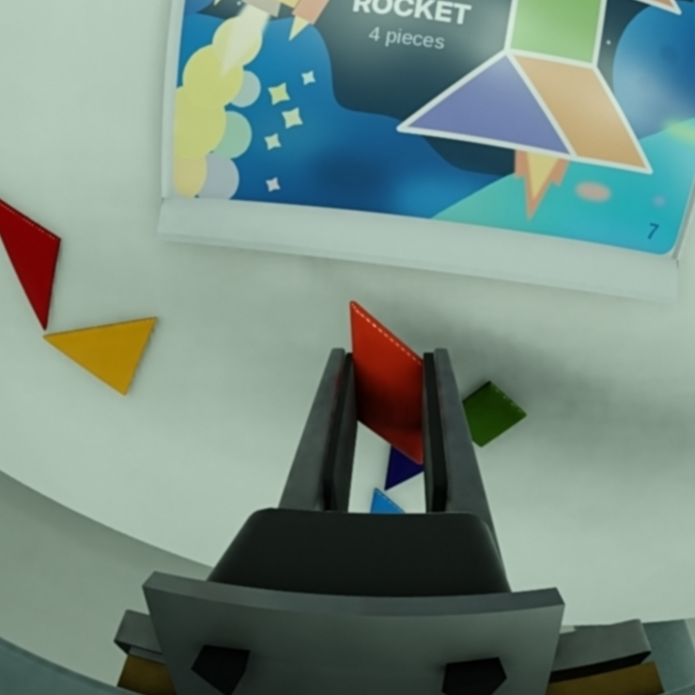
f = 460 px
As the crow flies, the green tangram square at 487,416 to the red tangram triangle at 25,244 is 24 cm.
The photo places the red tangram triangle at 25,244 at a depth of 19 cm.
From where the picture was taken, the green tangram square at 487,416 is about 21 cm away.
